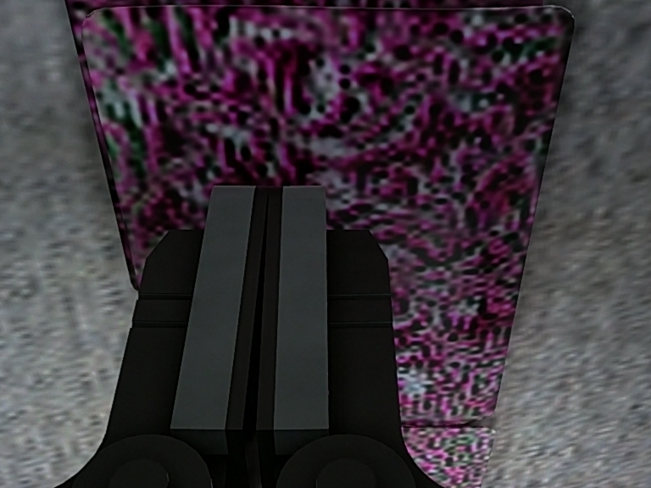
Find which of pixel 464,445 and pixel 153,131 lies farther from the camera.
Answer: pixel 464,445
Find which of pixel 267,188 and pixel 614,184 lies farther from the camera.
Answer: pixel 614,184
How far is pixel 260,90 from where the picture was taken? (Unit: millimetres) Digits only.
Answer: 116
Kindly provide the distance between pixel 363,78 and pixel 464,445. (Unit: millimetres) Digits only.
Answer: 84
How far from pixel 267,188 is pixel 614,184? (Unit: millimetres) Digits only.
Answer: 54
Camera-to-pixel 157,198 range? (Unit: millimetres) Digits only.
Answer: 128
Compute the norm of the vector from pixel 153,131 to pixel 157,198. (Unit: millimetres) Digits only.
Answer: 11
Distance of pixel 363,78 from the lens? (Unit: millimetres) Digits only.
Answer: 114
